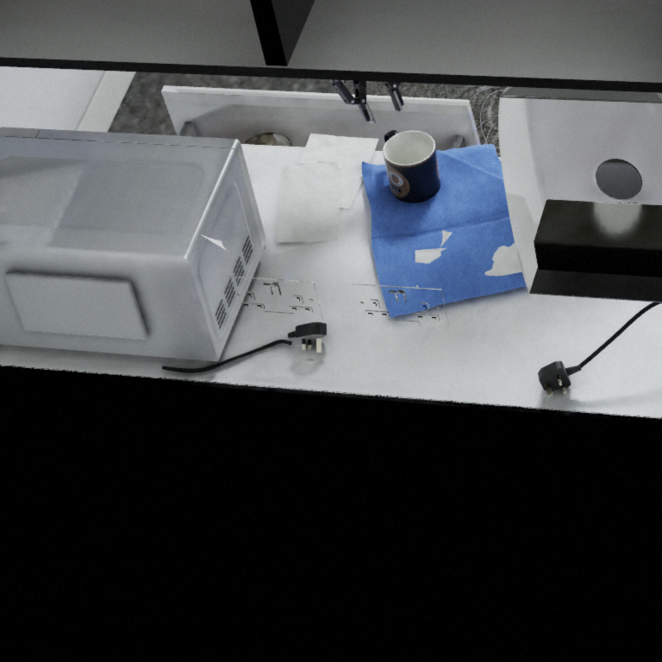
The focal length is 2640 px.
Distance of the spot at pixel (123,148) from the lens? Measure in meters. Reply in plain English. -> That's 4.37 m.
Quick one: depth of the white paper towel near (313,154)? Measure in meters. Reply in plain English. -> Estimated at 4.66 m.
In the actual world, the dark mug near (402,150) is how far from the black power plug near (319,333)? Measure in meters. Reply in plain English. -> It's about 0.43 m.
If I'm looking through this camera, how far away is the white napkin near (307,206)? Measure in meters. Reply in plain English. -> It's 4.57 m away.
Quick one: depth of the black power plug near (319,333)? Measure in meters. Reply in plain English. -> 4.29 m or so.
